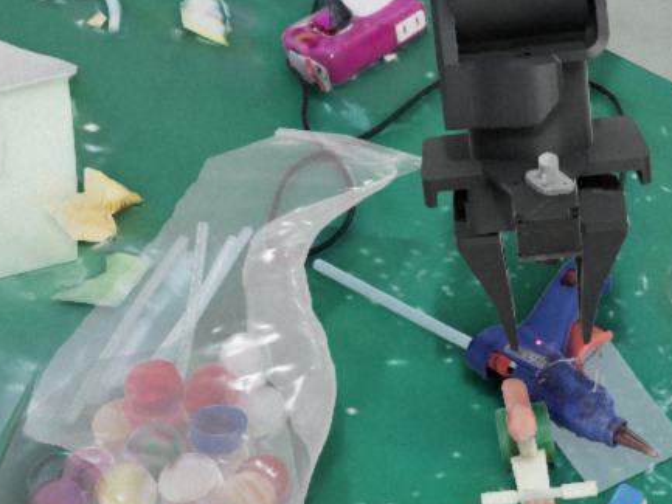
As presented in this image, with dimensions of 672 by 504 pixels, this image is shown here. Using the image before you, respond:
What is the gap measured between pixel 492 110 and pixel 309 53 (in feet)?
1.315

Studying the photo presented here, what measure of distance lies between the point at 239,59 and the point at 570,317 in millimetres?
377

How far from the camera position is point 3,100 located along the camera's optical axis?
0.980m

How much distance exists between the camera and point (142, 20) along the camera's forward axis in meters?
1.031

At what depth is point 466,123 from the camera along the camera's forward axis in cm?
54.6

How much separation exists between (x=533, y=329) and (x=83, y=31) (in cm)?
50.0

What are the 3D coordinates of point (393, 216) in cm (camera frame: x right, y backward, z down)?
(3.8, -83.0, -2.4)

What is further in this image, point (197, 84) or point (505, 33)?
point (197, 84)

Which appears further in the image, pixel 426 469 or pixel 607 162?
pixel 426 469

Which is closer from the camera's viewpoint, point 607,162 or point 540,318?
point 607,162

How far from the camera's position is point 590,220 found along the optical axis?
553mm

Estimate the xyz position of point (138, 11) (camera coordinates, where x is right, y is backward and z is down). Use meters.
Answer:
(-0.161, -1.041, -0.198)

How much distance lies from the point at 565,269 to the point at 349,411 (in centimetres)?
15.3

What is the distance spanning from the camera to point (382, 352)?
2.469 feet

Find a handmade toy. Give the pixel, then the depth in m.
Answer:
(522,436), 0.627 m

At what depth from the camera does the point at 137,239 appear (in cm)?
85.3

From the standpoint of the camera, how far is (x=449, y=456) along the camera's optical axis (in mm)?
695

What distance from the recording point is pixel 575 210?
0.480 m
